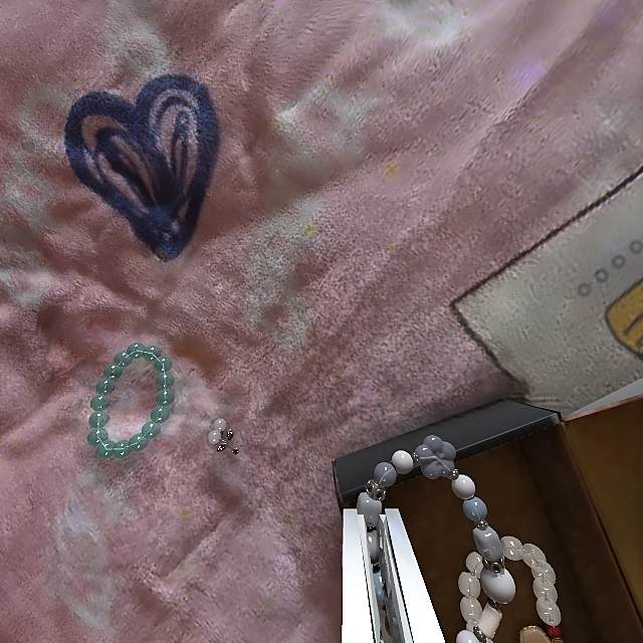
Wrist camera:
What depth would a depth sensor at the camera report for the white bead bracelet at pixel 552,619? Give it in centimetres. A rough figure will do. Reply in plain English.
In this image, the depth of the white bead bracelet at pixel 552,619 is roughly 15 centimeters.
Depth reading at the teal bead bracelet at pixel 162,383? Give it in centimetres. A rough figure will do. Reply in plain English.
The camera sees the teal bead bracelet at pixel 162,383 at a depth of 20 centimeters.
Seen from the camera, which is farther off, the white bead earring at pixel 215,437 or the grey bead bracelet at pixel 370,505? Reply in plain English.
When the white bead earring at pixel 215,437 and the grey bead bracelet at pixel 370,505 are compared by camera distance, the farther is the white bead earring.
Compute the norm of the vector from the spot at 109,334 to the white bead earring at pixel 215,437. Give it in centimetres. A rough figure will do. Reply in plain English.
The distance of the spot at 109,334 from the white bead earring at pixel 215,437 is about 11 centimeters.
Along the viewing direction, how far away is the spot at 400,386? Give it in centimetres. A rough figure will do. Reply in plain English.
The estimated depth of the spot at 400,386 from the camera is 17 centimeters.
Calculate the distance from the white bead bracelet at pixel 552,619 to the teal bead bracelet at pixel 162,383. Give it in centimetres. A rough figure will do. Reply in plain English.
The vector from the white bead bracelet at pixel 552,619 to the teal bead bracelet at pixel 162,383 has a length of 25 centimeters.
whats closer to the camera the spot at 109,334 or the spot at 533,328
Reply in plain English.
Out of the spot at 109,334 and the spot at 533,328, closest to the camera is the spot at 533,328.
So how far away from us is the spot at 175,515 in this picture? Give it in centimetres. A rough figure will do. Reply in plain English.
The depth at the spot at 175,515 is 19 centimeters.
